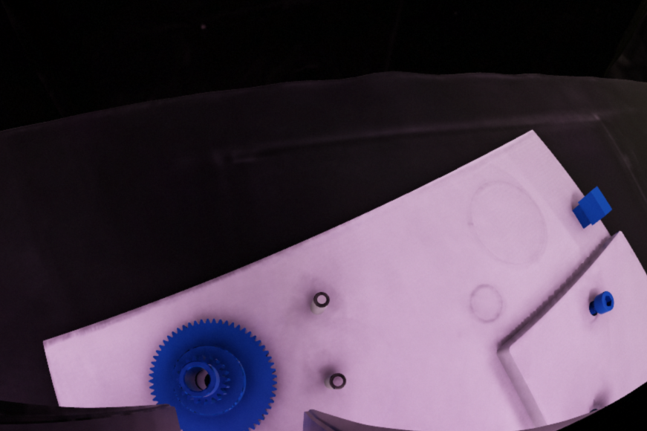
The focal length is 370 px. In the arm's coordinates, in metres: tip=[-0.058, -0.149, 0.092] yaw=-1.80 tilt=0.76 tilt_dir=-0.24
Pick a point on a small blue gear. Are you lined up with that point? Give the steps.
Small blue gear: pixel (213, 372)
Spot straight below the gripper: (255, 406)
Offset right in the picture ≈ -0.015 m
Offset up in the picture ≈ 0.015 m
Picture right, in the arm's axes = (cos(yaw), sin(yaw)) = (cos(-1.80), sin(-1.80)) = (-0.227, -0.974)
Picture up, in the arm's axes = (-sin(yaw), cos(yaw)) = (0.974, -0.227)
Move = offset right * picture right + offset up * picture up = -0.015 * (-0.227, -0.974) + 0.015 * (0.974, -0.227) = (0.018, 0.011) m
Target = tip + move = (-0.058, -0.149) + (0.018, 0.011) = (-0.040, -0.138) m
Distance to move = sqrt(0.018^2 + 0.011^2) = 0.021 m
Lined up (within 0.02 m)? 0.021 >= 0.02, so no
